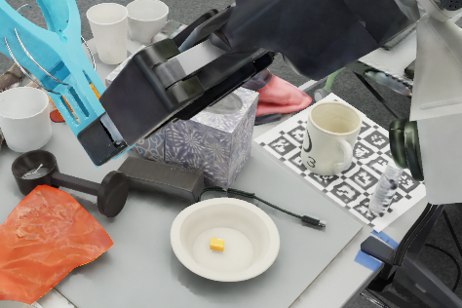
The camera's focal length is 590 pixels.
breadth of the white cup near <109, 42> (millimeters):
64
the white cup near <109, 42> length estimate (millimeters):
116
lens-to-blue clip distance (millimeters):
318
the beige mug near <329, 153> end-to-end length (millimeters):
124
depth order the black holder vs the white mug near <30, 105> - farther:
white mug
